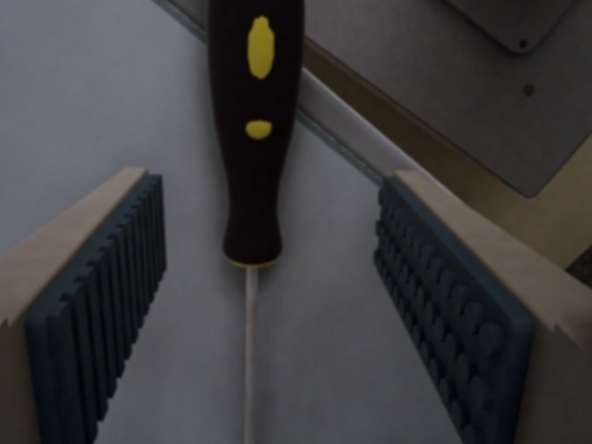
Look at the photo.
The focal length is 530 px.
Let me know the depth of the surface at (28,174). Use metres.
0.145 m
Let me know the depth of the surface at (181,53). Use metres.
0.136 m
Is it more than 0.09 m from the camera to the surface at (353,351)? Return a boolean.
True
In this picture, how far from the camera is the surface at (327,290) (metres)?
0.162 m
what is the distance from camera to the surface at (522,165) minus the distance to the surface at (385,433)
Use metres.
0.426 m
